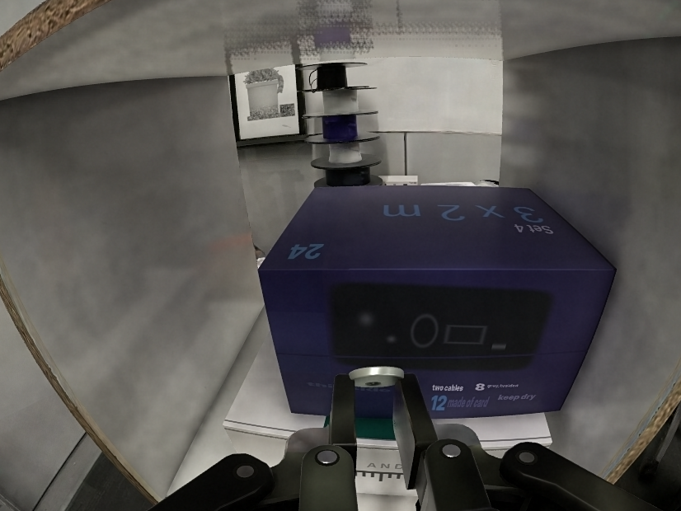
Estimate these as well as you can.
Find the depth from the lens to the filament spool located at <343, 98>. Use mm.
849 millimetres

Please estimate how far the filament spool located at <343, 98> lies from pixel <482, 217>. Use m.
0.755 metres

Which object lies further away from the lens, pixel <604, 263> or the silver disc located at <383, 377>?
pixel <604, 263>

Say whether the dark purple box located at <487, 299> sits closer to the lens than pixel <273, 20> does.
no

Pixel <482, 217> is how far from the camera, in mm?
202 millimetres

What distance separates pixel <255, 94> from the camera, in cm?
109.5 centimetres

